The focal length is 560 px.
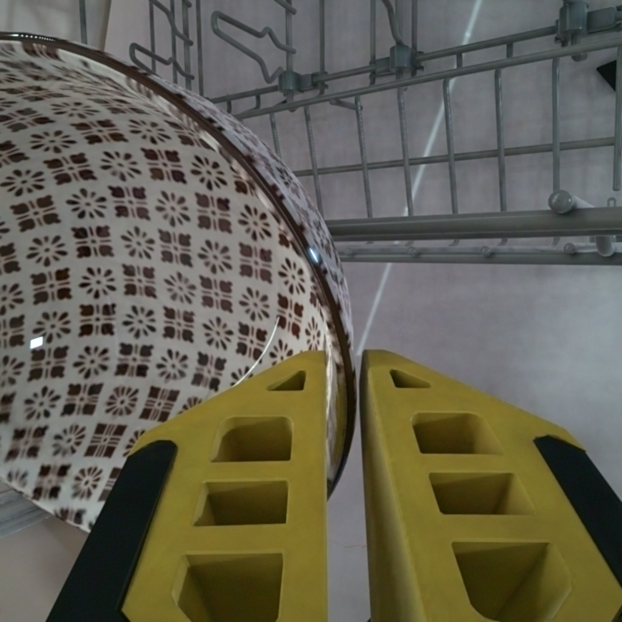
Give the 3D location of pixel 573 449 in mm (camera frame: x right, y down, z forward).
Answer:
(34, 18, 72)

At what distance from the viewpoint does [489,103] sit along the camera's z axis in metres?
0.358

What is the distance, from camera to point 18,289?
0.502 ft

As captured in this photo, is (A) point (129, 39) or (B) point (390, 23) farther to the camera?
(A) point (129, 39)

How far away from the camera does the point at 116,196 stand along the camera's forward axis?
15.1cm

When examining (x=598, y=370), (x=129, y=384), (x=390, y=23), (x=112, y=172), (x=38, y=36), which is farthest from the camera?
(x=598, y=370)

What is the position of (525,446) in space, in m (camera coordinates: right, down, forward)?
(0.028, 0.018, 0.073)

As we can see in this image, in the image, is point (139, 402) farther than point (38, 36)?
Yes

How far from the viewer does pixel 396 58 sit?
1.104 feet

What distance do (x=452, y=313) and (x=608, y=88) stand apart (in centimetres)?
16.4

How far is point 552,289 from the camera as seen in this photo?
349 millimetres

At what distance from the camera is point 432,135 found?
1.254 ft

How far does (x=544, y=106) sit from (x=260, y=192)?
0.316 m

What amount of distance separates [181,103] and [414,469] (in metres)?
0.060

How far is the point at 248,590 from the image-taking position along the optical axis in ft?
0.218

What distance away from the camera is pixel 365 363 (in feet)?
0.319

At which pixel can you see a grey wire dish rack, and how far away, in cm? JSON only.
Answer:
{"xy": [488, 225], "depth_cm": 12.8}
